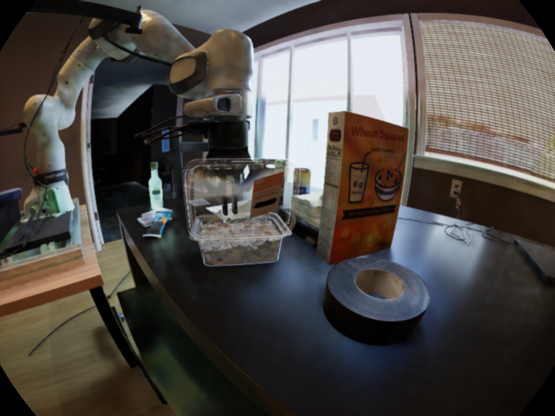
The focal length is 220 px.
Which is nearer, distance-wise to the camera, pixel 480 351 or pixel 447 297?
pixel 480 351

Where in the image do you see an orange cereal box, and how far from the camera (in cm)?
(366,175), 38.2 cm

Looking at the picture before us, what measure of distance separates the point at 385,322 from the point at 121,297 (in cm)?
83.8

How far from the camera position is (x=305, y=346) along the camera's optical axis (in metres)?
0.222

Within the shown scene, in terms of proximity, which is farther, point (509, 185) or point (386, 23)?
point (386, 23)

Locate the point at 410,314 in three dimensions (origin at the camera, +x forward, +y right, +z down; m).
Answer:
(0.204, 0.157, 0.126)

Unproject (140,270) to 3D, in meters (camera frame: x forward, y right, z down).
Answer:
(0.727, -0.541, 0.247)

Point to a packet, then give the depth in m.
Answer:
(157, 227), 0.514 m

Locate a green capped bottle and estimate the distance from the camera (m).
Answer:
(155, 199), 0.684 m

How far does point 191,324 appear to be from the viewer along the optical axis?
25.1 cm

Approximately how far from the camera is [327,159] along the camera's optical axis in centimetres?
38.8

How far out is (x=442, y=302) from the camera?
0.892 feet

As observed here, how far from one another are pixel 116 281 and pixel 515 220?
2.836 meters

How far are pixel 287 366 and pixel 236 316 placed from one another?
0.336 ft

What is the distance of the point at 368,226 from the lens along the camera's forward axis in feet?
1.386

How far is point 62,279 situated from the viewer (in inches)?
11.11

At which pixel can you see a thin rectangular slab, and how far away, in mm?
(522,244), 400 mm

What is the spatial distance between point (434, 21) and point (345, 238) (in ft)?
5.715

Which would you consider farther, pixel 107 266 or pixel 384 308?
pixel 107 266

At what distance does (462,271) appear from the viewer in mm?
349

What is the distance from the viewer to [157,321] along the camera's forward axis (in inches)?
22.02
